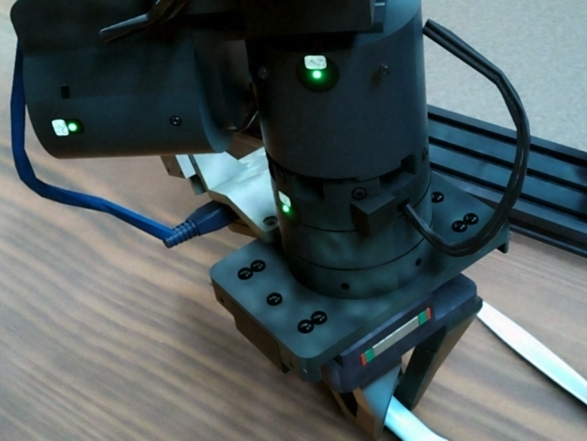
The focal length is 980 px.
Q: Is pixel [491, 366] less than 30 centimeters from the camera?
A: No.
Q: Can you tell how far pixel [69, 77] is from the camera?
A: Around 31.2 centimeters.
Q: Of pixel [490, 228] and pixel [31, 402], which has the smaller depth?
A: Pixel [490, 228].
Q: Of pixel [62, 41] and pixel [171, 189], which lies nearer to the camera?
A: Pixel [62, 41].
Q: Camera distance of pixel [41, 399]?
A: Around 46.9 centimeters.
